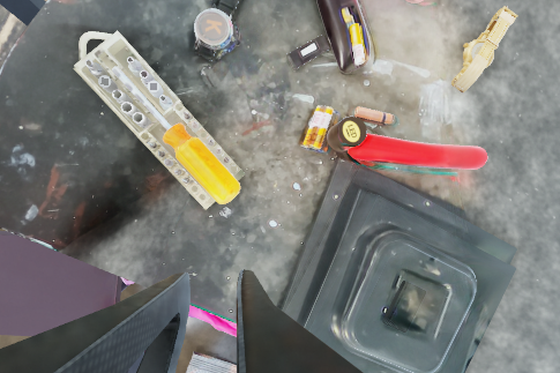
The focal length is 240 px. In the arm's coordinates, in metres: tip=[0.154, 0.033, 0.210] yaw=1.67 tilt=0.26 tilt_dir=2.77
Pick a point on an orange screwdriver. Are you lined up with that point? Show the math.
Orange screwdriver: at (214, 178)
Where the gripper would land: (217, 214)
Offset right in the image: about -0.003 m
Offset up in the image: about 0.041 m
Image right, in the arm's axes = (cos(yaw), sin(yaw)) = (cos(1.67), sin(1.67)) = (-0.099, 0.995)
Image up, in the arm's axes = (-sin(yaw), cos(yaw)) = (-0.995, -0.099)
Move = offset right * image right + offset up * image up = -0.003 * (-0.099, 0.995) + 0.041 * (-0.995, -0.099) = (-0.040, -0.007) m
New position = tip + move = (0.154, 0.033) + (-0.040, -0.007) = (0.114, 0.026) m
Distance to move = sqrt((-0.040)^2 + (-0.007)^2) = 0.041 m
Lined up (within 0.02 m)? 0.041 >= 0.02, so no
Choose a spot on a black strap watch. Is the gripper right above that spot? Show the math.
Black strap watch: at (217, 35)
Where the gripper would land: (217, 214)
Offset right in the image: about 0.000 m
Offset up in the image: about 0.199 m
Image right, in the arm's axes = (cos(yaw), sin(yaw)) = (cos(1.67), sin(1.67)) = (-0.099, 0.995)
Image up, in the arm's axes = (-sin(yaw), cos(yaw)) = (-0.995, -0.099)
Move = offset right * image right + offset up * image up = 0.000 * (-0.099, 0.995) + 0.199 * (-0.995, -0.099) = (-0.198, -0.020) m
New position = tip + move = (0.154, 0.033) + (-0.198, -0.020) = (-0.044, 0.013) m
Distance to move = sqrt((-0.198)^2 + (-0.020)^2) = 0.199 m
Lined up (within 0.02 m)? 0.199 >= 0.02, so no
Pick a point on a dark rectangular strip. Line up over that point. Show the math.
Dark rectangular strip: at (314, 51)
Where the gripper would land: (217, 214)
Offset right in the image: about 0.115 m
Offset up in the image: about 0.194 m
Image right, in the arm's axes = (cos(yaw), sin(yaw)) = (cos(1.67), sin(1.67)) = (-0.099, 0.995)
Image up, in the arm's axes = (-sin(yaw), cos(yaw)) = (-0.995, -0.099)
Move = offset right * image right + offset up * image up = 0.115 * (-0.099, 0.995) + 0.194 * (-0.995, -0.099) = (-0.204, 0.095) m
New position = tip + move = (0.154, 0.033) + (-0.204, 0.095) = (-0.050, 0.128) m
Distance to move = sqrt((-0.204)^2 + 0.095^2) = 0.225 m
Lined up before moving (within 0.02 m)? 0.225 >= 0.02, so no
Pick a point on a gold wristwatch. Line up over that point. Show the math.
Gold wristwatch: at (485, 54)
Where the gripper would land: (217, 214)
Offset right in the image: about 0.316 m
Offset up in the image: about 0.190 m
Image right, in the arm's axes = (cos(yaw), sin(yaw)) = (cos(1.67), sin(1.67)) = (-0.099, 0.995)
Image up, in the arm's axes = (-sin(yaw), cos(yaw)) = (-0.995, -0.099)
Move = offset right * image right + offset up * image up = 0.316 * (-0.099, 0.995) + 0.190 * (-0.995, -0.099) = (-0.220, 0.296) m
New position = tip + move = (0.154, 0.033) + (-0.220, 0.296) = (-0.066, 0.329) m
Distance to move = sqrt((-0.220)^2 + 0.296^2) = 0.369 m
Lined up before moving (within 0.02 m)? 0.369 >= 0.02, so no
